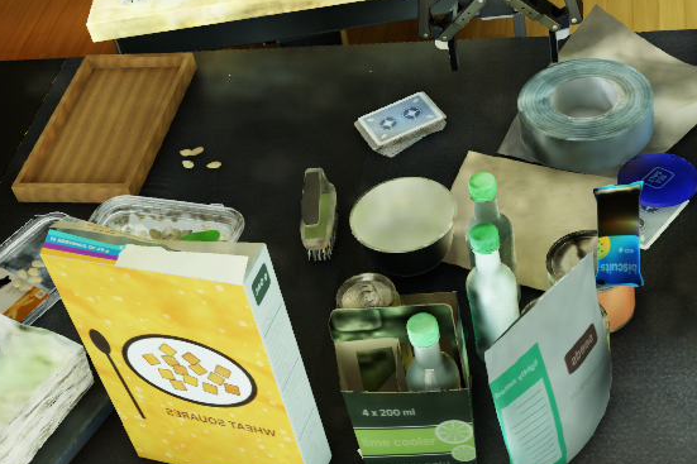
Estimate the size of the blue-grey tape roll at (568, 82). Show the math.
Actual size ≈ 14.9 cm
Opposite edges: (518, 115), (653, 115)
Size in pixels = 653 - 518 = 135 px
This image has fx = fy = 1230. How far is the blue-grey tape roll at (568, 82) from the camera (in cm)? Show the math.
Distance = focal length × actual size / size in pixels = 1230 × 14.9 / 135 = 135.8 cm
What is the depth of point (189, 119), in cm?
160.8
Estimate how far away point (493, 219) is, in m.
1.189
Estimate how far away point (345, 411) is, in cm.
120.9
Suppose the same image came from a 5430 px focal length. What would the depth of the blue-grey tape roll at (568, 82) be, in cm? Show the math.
Distance = focal length × actual size / size in pixels = 5430 × 14.9 / 135 = 599.3 cm
